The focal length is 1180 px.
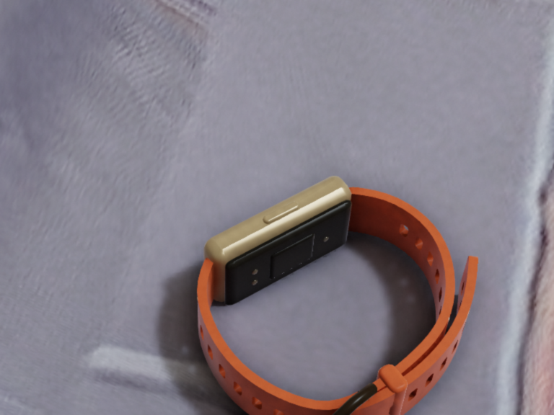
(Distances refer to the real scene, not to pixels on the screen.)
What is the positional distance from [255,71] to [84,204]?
2.86 inches

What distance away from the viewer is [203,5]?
0.387 m

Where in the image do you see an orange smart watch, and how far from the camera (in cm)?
(248, 266), 30.6 cm

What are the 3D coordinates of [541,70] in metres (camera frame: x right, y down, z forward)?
(0.083, -0.043, 0.372)

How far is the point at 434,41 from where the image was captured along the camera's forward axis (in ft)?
1.245

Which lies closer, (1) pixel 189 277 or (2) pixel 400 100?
(1) pixel 189 277

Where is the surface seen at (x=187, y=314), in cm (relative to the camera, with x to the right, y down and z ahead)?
(-2.4, 2.8, 31.3)

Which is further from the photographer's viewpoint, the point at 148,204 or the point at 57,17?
the point at 57,17

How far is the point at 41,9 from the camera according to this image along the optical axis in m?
0.371

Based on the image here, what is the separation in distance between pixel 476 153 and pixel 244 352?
97mm

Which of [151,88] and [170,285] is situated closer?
[170,285]

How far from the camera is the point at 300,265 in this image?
323mm

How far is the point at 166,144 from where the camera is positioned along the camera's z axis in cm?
34.8

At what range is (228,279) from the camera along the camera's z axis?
306 millimetres

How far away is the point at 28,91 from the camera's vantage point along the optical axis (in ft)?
1.166

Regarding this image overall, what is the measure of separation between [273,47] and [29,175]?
0.089 m

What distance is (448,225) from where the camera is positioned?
1.104 feet

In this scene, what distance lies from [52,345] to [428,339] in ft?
0.315
